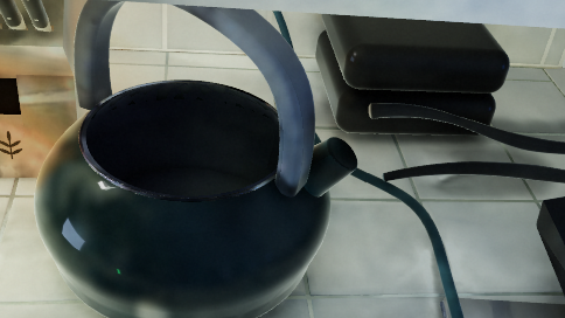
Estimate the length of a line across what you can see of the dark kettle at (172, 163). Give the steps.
Actual size ≈ 18.5 cm
Edge pixels: (62, 135), (331, 204)
Apparent size = √((331 − 62)² + (204 − 135)²) = 278 px
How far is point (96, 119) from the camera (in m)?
0.531
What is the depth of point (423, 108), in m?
0.636
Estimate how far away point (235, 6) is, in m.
0.355
